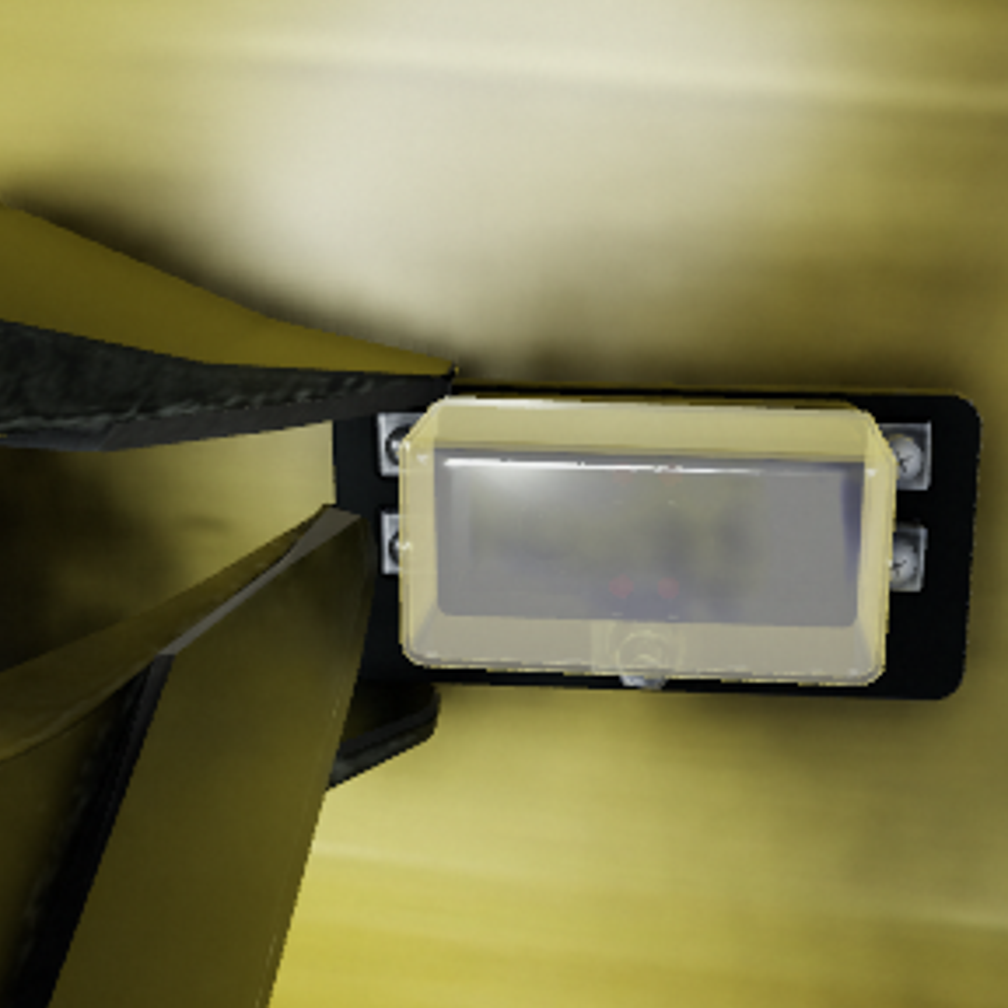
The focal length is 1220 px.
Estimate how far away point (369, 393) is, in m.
0.173
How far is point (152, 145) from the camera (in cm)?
19.1
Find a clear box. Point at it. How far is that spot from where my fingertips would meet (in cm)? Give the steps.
Where the fingertips would meet: pixel (703, 519), depth ≈ 14.4 cm
Clear box: pixel (586, 498), depth ≈ 15.9 cm
Ahead = object depth - fingertip depth = 15.9 - 14.4 = 1.5 cm
Right of the fingertips ≈ -1.4 cm
Down from the fingertips ≈ -0.1 cm
Straight-line distance = √(ahead² + right² + down²) = √(1.5² + (-1.4)² + (-0.1)²) = 2.1 cm
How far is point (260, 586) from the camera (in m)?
0.115
